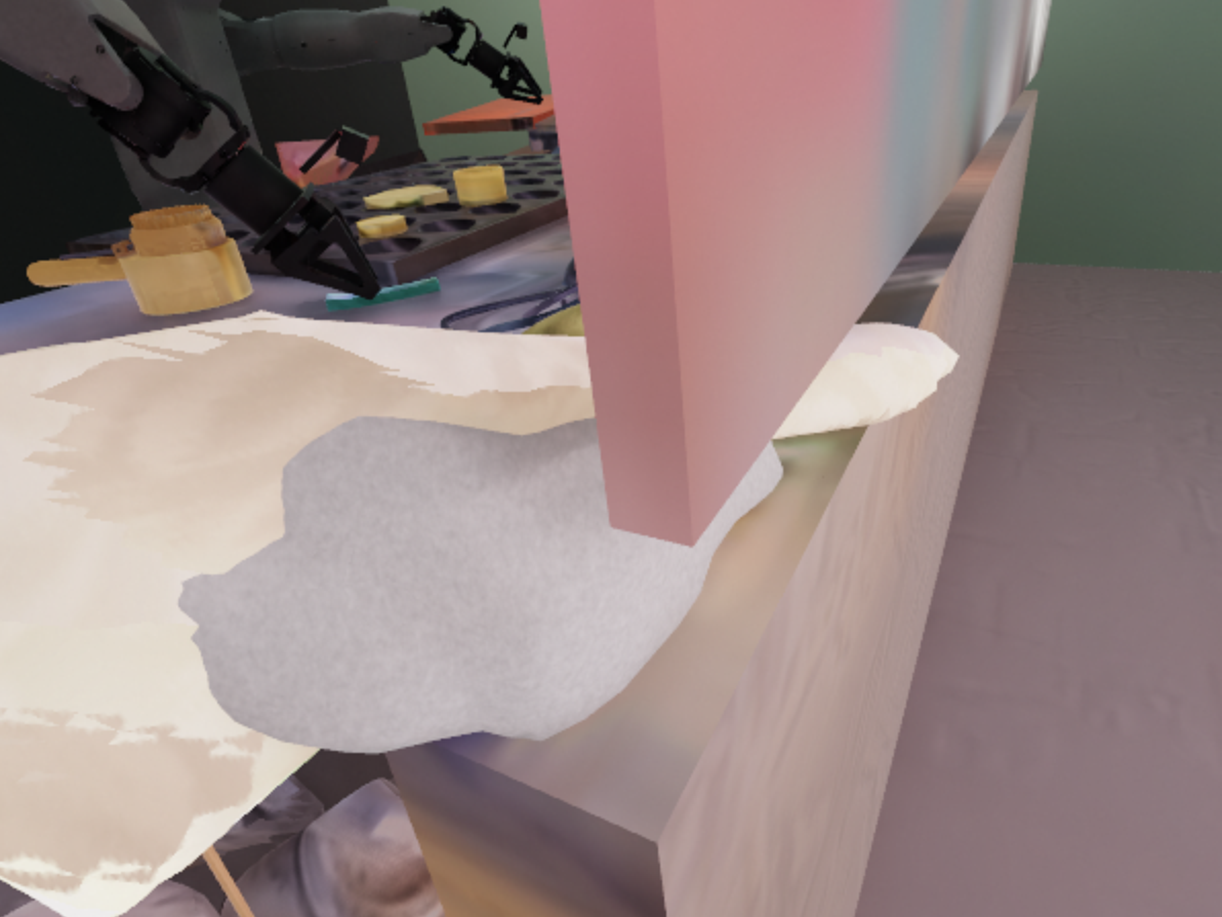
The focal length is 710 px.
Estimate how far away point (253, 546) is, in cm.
23.2
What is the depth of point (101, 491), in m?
0.216
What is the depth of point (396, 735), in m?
0.236
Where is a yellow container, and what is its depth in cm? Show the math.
Pixel: (177, 251)
Edges: (45, 286), (237, 248)
Apparent span = √((237 - 45)² + (286 - 248)²) = 196 px
Real span ≈ 20.8 cm
Depth = focal length × real span / apparent span = 710 × 20.8 / 196 = 75.3 cm
